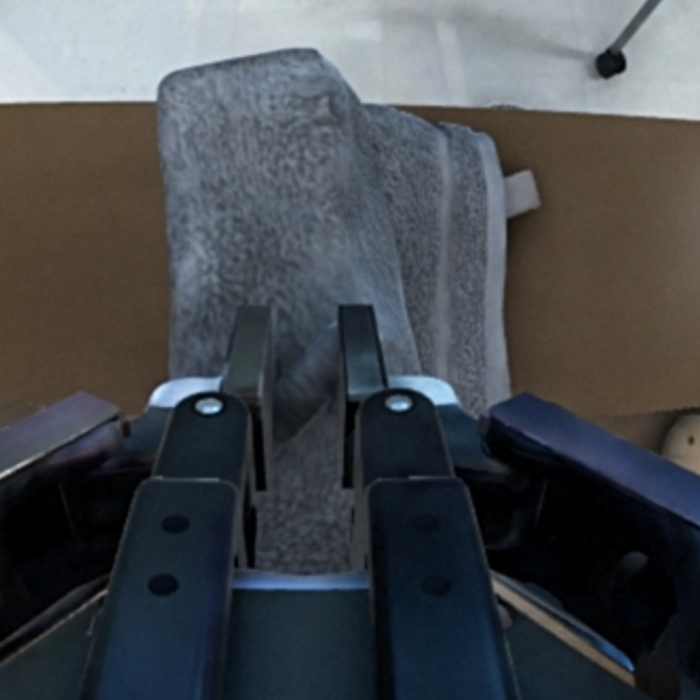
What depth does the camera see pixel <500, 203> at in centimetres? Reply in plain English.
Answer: The camera is separated from pixel <500, 203> by 25.5 centimeters.
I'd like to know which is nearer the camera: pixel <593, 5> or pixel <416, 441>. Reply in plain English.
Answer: Between pixel <593, 5> and pixel <416, 441>, the one more in the foreground is pixel <416, 441>.
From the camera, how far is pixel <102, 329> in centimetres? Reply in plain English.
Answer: Seen from the camera, pixel <102, 329> lies at a depth of 27.8 centimeters.
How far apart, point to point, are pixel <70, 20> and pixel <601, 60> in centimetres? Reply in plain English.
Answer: The 3D distance between pixel <70, 20> and pixel <601, 60> comes to 106.3 centimeters.
